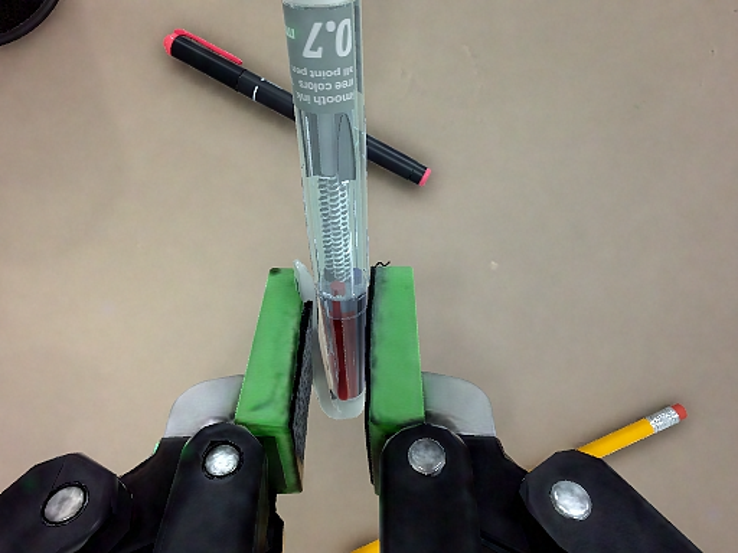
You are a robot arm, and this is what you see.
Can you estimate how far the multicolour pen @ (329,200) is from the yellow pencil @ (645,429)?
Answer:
0.209 metres.
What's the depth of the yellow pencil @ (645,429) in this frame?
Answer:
0.234 metres.
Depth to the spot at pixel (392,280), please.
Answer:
0.104 metres.
